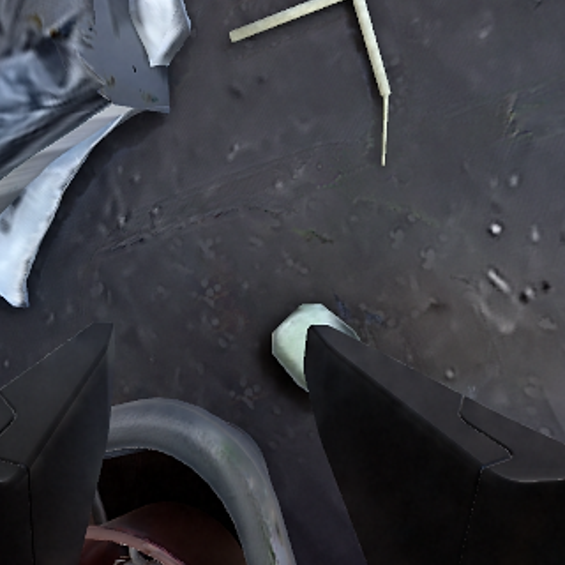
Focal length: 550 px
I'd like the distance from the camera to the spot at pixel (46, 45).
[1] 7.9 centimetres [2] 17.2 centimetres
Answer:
2
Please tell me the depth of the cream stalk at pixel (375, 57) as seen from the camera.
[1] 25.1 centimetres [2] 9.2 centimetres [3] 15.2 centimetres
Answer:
1
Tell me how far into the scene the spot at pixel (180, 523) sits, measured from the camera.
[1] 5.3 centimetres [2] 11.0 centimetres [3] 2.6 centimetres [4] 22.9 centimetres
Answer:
4
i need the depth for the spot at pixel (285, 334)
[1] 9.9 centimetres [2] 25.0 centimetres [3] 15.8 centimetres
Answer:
2
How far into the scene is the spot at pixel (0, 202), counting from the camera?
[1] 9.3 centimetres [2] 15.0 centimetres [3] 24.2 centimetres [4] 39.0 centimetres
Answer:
3
